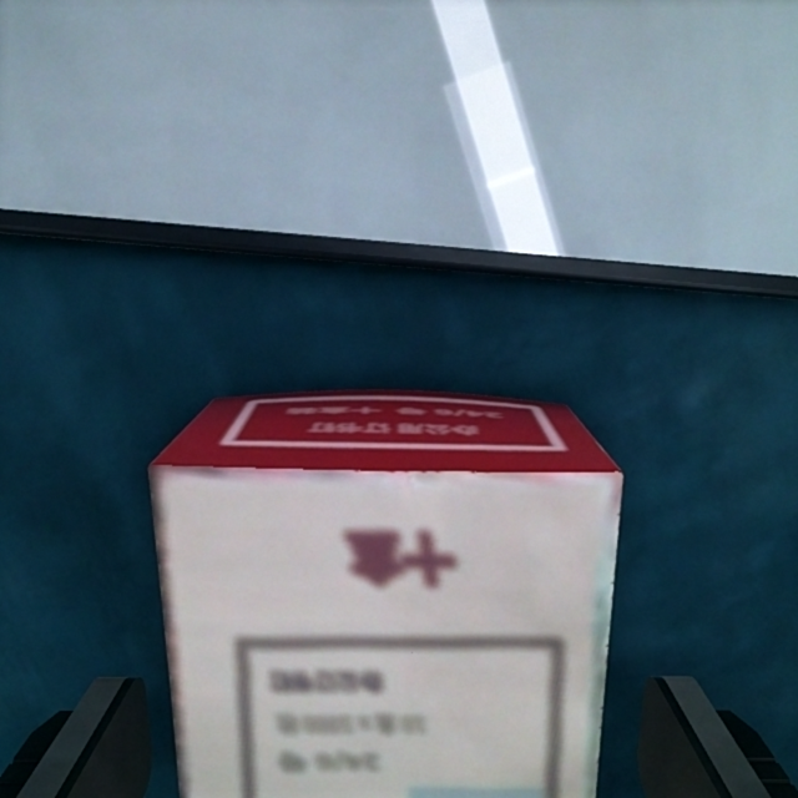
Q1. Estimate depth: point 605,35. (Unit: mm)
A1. 114 mm or so.

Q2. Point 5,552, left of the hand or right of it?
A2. Point 5,552? left.

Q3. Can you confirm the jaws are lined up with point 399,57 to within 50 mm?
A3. no

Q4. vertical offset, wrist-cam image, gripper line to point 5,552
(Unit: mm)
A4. Offset is 18 mm up.

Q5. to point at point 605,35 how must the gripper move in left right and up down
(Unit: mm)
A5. The offset is 34 mm right and 113 mm up.

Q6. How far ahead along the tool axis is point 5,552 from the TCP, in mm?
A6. About 21 mm, forward only.

